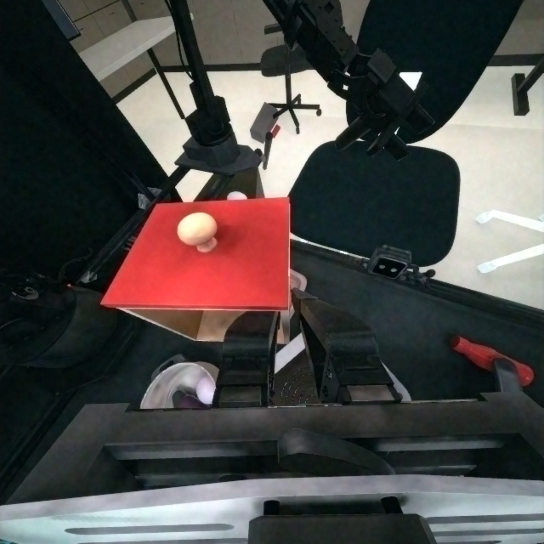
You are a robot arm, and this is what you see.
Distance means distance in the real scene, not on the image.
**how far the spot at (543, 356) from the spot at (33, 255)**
About 0.920 meters apart.

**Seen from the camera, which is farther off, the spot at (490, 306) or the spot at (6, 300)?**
The spot at (490, 306) is more distant.

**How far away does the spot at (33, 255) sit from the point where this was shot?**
About 0.395 meters.

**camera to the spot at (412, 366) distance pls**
Roughly 0.262 meters.

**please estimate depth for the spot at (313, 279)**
Close to 0.342 meters.

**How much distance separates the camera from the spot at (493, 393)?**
About 0.061 meters.

